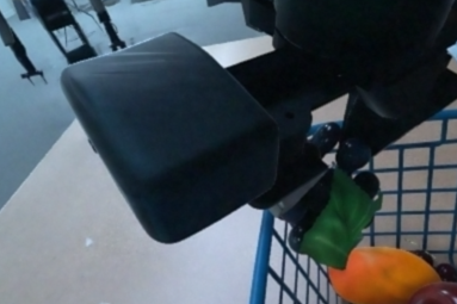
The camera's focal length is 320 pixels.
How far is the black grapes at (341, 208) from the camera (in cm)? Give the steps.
Real size ≈ 5.7 cm
Opposite edges: (302, 255), (372, 172)
Apparent size = √((372 - 302)² + (255 - 172)²) = 109 px
Depth = focal length × real size / apparent size = 320 × 5.7 / 109 = 16.7 cm
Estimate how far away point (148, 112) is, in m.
0.077
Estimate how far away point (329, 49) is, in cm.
9.6
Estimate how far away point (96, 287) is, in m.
0.437
